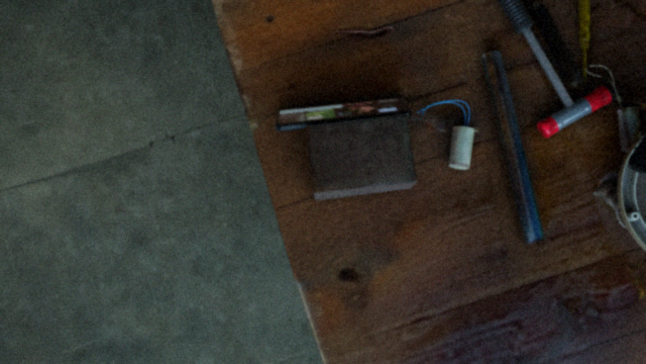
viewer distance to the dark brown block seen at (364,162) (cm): 88.7
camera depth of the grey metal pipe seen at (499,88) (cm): 95.2
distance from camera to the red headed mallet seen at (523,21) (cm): 96.6
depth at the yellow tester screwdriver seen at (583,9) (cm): 98.0
